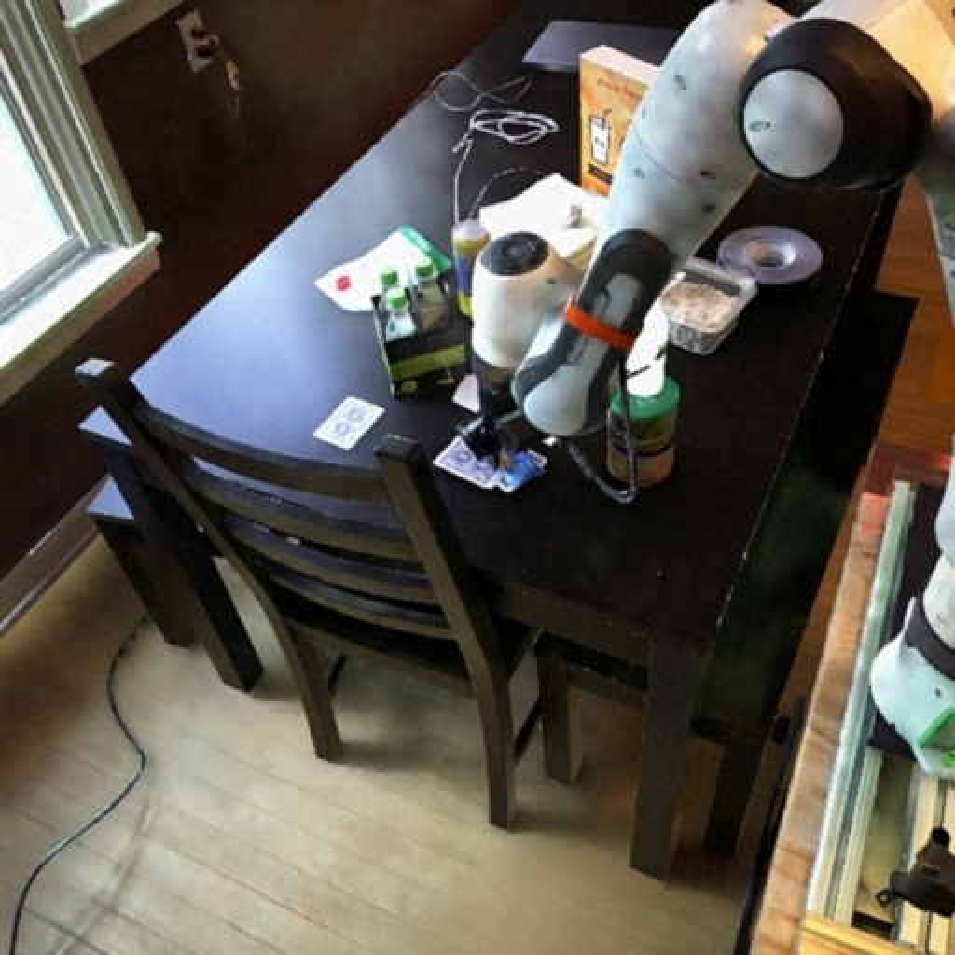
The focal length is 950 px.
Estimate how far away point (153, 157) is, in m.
2.110
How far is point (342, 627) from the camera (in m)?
1.468
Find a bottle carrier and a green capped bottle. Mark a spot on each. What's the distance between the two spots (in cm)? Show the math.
Bottle carrier: at (428, 351), depth ≈ 132.9 cm
Green capped bottle: at (426, 301), depth ≈ 134.8 cm
Gap across the image ≈ 7.4 cm
Depth gap = 134.8 - 132.9 = 1.9 cm
Distance = √(gap across the image² + depth gap²) = √(7.4² + 1.9²) = 7.6 cm
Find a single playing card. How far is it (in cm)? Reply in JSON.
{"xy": [359, 420], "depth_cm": 135.0}
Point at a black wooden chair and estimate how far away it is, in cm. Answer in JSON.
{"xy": [340, 607], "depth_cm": 134.2}
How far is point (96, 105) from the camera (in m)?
1.933
